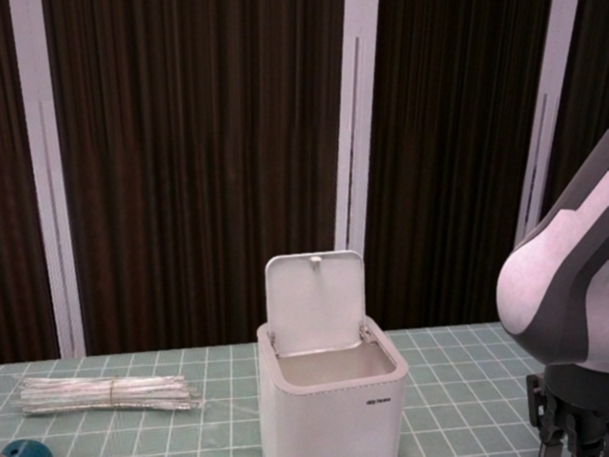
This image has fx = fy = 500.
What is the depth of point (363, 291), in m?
0.59
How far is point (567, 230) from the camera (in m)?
0.33
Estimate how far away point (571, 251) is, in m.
0.33
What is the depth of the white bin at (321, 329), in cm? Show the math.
Actual size ≈ 14.8 cm
Opposite edges: (258, 353), (399, 353)
Apparent size = 399 − 258 = 141 px
Distance = focal length × actual size / apparent size = 500 × 14.8 / 141 = 52.5 cm
